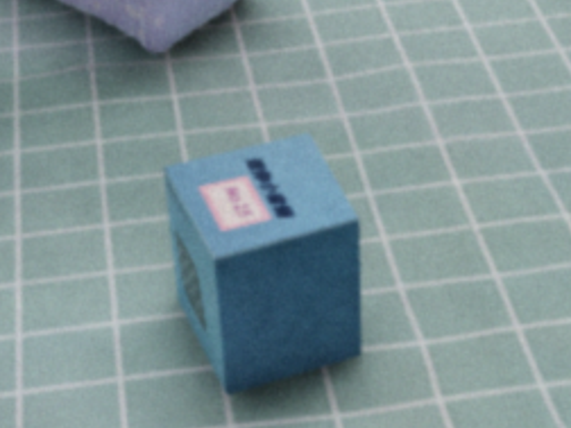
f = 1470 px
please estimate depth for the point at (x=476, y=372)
27.3 in
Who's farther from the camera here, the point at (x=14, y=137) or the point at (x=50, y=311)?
the point at (x=14, y=137)
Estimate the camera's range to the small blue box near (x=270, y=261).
25.6 in
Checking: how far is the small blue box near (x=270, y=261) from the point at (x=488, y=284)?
5.6 in
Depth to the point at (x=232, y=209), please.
26.1 in
